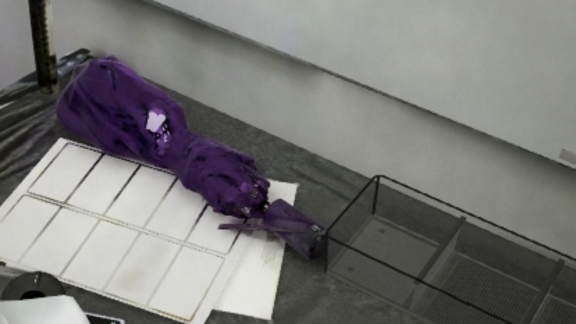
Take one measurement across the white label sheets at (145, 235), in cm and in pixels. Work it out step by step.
Actual size ≈ 27.9 cm
Endpoints: (13, 191), (234, 266)
Apparent size = √((234 - 13)² + (266 - 191)²) = 233 px
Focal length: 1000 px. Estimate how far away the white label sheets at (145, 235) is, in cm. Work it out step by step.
Depth = focal length · actual size / apparent size = 1000 · 27.9 / 233 = 119.7 cm
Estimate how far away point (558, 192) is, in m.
1.07
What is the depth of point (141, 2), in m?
1.30
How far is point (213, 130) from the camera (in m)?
1.28
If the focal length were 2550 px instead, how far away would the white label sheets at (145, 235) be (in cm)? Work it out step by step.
Depth = focal length · actual size / apparent size = 2550 · 27.9 / 233 = 305.3 cm
